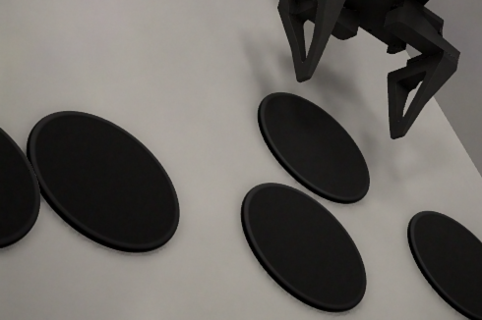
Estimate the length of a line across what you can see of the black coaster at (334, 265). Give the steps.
True size: about 11.2 cm
Edge pixels: (247, 192), (359, 303)
Size in the image = sqrt((359 - 247)^2 + (303 - 192)^2) = 158 px
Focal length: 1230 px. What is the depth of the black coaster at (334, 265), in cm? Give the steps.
Distance = focal length * true size / size in the image = 1230 * 11.2 / 158 = 87.2 cm
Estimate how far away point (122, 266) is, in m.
0.750
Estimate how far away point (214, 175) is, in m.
0.878
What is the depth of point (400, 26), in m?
0.989
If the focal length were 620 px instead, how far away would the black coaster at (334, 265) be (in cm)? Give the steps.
Distance = focal length * true size / size in the image = 620 * 11.2 / 158 = 43.9 cm
